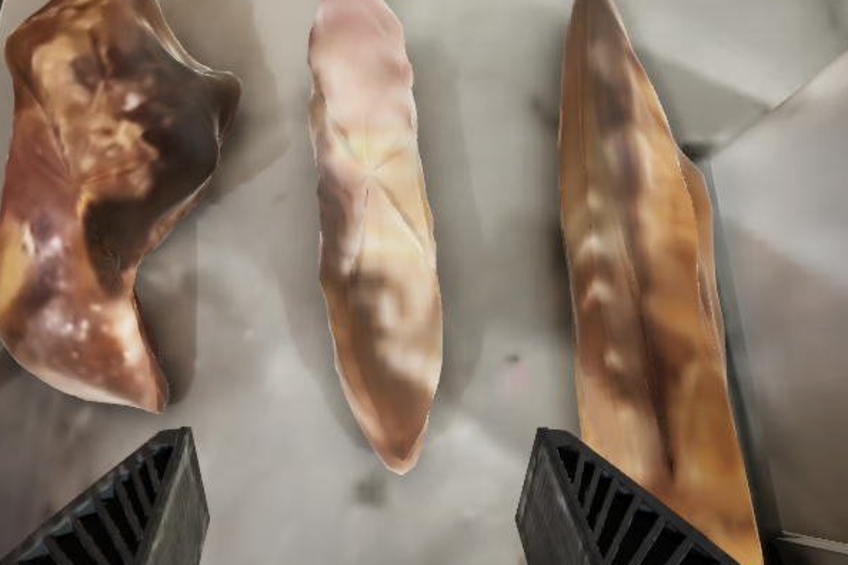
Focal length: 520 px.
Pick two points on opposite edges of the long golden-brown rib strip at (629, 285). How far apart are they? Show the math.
Actual size ≈ 5.4 cm
Endpoints: (571, 294), (715, 273)
Size in the image = √((715 − 571)² + (294 − 273)²) = 146 px
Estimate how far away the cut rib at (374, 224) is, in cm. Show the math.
Actual size ≈ 4.0 cm
Endpoints: (321, 229), (433, 219)
Size in the image = √((433 − 321)² + (229 − 219)²) = 112 px
Depth = focal length × actual size ÷ size in the image = 520 × 4.0 ÷ 112 = 18.6 cm
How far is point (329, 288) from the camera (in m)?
0.17
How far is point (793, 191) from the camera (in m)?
0.17
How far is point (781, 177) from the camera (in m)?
0.18
